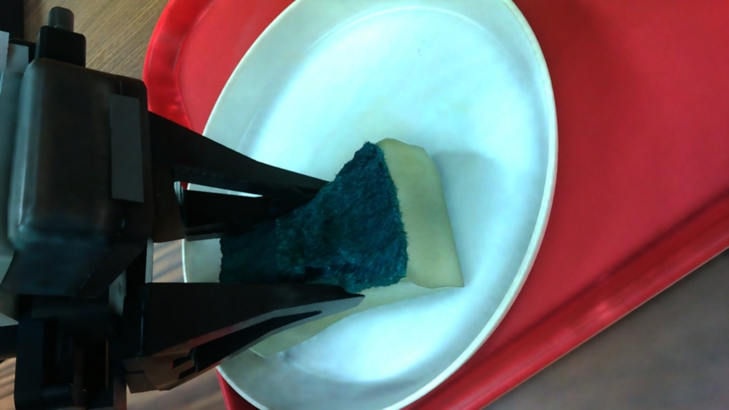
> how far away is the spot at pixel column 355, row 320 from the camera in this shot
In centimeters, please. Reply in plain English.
The camera depth at the spot at pixel column 355, row 320 is 23.2 cm.
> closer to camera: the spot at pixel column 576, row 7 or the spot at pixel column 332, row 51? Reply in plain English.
The nearer to the camera, of the spot at pixel column 576, row 7 and the spot at pixel column 332, row 51, is the spot at pixel column 576, row 7.
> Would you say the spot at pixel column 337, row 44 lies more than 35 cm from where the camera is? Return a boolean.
False
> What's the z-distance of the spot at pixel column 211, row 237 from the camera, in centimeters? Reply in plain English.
The range from the camera to the spot at pixel column 211, row 237 is 24.1 cm.
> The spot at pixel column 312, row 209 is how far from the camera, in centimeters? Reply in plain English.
Relative to the camera, the spot at pixel column 312, row 209 sits at a depth of 22.1 cm.
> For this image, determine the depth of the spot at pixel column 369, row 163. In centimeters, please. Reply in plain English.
In camera coordinates, the spot at pixel column 369, row 163 has a depth of 20.3 cm.
